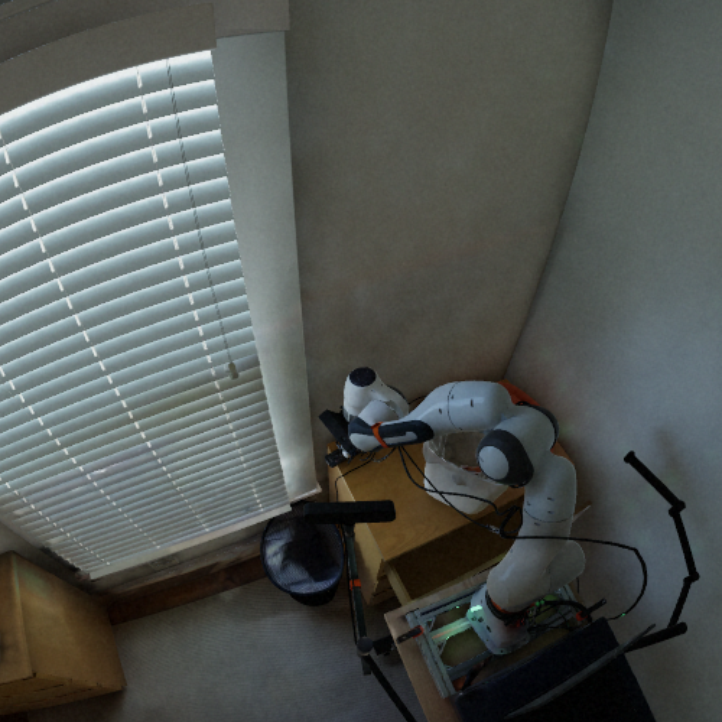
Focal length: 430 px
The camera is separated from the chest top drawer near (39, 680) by eighty-five centimetres.
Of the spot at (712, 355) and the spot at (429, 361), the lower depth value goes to the spot at (712, 355).
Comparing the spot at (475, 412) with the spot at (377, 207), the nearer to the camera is the spot at (475, 412).
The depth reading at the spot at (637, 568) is one hundred twenty-four centimetres.
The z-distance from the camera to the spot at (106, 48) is forty-one centimetres.
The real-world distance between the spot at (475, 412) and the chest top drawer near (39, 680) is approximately one hundred fifty-nine centimetres.
